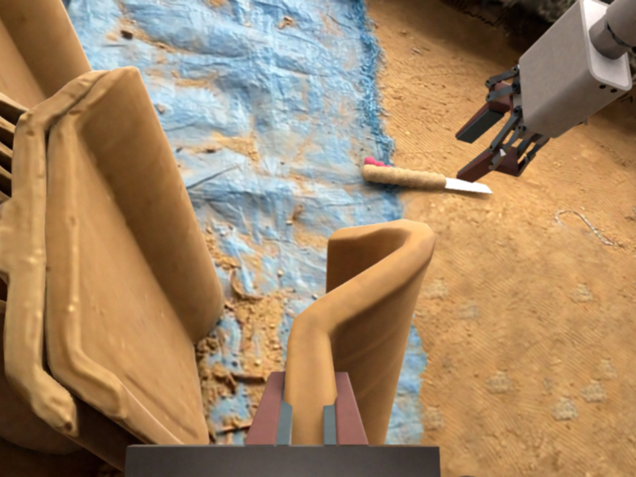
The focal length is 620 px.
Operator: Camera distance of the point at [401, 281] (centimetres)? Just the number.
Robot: 18.7
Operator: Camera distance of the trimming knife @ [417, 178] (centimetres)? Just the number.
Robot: 72.1
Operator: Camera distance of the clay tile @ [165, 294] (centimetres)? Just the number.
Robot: 49.4
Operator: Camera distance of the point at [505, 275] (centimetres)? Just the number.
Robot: 69.1
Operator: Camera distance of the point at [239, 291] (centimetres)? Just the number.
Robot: 62.7
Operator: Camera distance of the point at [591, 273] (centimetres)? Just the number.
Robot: 71.4
